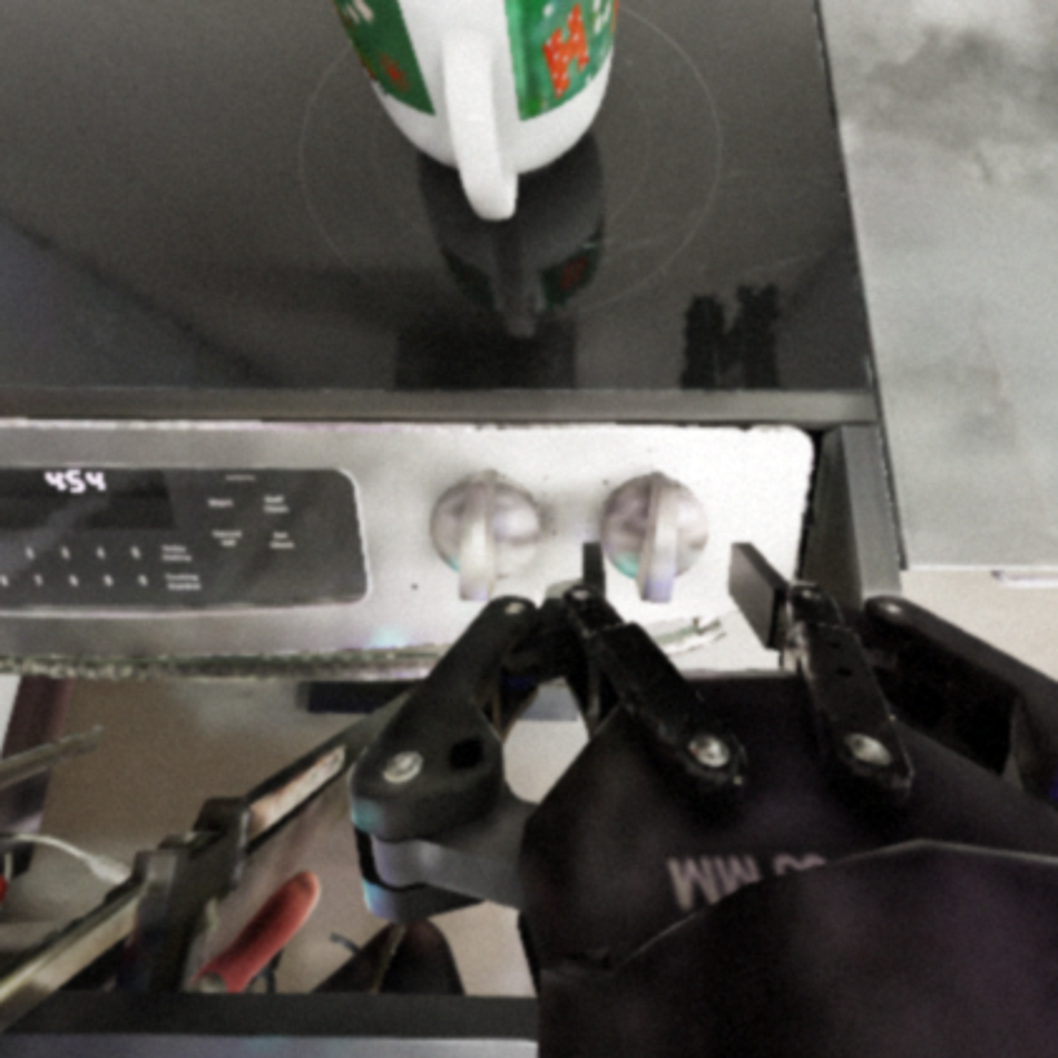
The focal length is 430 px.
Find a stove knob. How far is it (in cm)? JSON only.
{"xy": [486, 544], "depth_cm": 17.8}
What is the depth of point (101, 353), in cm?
20.9
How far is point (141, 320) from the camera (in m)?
0.213
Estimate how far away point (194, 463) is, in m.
0.203
